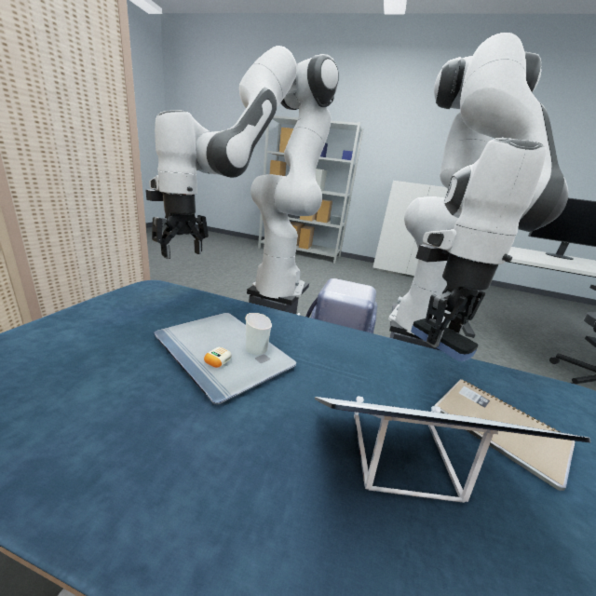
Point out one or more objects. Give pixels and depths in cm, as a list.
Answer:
- flat rectangular slab [212, 334]: 73.0 cm
- white container [257, 324]: 71.0 cm
- white board [506, 427]: 32.1 cm
- white stand [369, 479]: 41.5 cm

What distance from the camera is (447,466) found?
47.2 cm

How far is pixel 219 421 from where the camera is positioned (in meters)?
0.504

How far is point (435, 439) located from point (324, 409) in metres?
0.204

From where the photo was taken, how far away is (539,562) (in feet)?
1.198

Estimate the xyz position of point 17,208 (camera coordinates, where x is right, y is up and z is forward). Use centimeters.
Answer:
(-93.4, 29.9, 96.2)

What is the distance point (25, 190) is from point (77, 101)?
1.189 ft

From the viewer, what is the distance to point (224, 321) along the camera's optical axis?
0.797 metres

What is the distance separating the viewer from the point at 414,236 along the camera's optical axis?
806mm

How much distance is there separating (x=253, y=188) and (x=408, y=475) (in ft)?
2.801

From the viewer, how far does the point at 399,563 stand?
346 mm

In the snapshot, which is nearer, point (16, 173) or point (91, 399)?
point (91, 399)

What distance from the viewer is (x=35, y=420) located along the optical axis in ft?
1.518

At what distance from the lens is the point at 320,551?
347mm

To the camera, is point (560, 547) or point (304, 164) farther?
point (304, 164)

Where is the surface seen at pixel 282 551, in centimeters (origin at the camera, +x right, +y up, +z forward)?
(-1.8, -30.1, 34.2)

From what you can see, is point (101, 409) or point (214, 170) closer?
point (101, 409)

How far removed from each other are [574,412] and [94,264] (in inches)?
64.57
